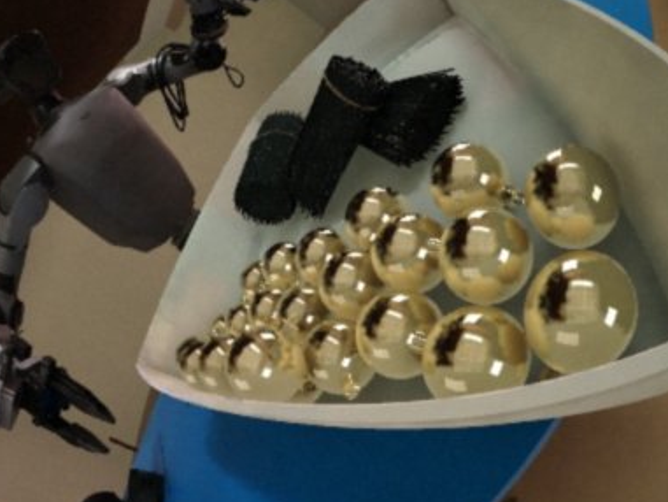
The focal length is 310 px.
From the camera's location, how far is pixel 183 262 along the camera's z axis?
0.793 feet

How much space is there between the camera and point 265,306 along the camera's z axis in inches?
6.54

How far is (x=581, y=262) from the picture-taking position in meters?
0.055

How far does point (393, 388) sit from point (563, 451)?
0.746 m

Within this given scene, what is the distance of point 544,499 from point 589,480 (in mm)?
118

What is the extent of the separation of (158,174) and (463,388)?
0.540 meters

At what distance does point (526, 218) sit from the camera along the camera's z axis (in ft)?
0.328

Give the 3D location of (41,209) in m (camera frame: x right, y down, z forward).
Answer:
(-0.429, -0.057, 0.315)

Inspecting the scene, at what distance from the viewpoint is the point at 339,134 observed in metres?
0.171

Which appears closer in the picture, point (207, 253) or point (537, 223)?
point (537, 223)

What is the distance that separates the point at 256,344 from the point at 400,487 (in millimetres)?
75

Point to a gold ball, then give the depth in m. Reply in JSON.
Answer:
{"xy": [568, 290], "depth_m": 0.053}

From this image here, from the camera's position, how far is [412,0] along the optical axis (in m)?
0.214

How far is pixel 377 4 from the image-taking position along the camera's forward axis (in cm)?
22.8

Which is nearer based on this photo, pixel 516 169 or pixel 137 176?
pixel 516 169

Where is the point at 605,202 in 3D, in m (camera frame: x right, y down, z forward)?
(0.070, -0.012, 0.058)

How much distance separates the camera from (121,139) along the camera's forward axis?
39.5cm

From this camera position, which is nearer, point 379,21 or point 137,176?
point 379,21
